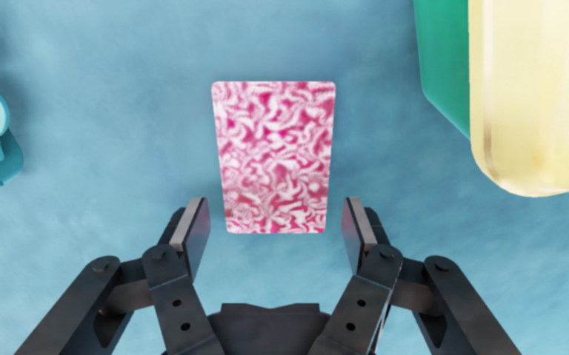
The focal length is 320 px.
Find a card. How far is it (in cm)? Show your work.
Pixel: (294, 133)
Edges: (218, 157), (330, 157)
Size in pixels = 330 − 218 = 112 px
True size ≈ 5.6 cm
Depth = focal length × true size ÷ size in pixels = 320 × 5.6 ÷ 112 = 16.0 cm
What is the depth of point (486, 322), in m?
0.093
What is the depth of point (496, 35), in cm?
7.2
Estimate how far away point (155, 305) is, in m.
0.092
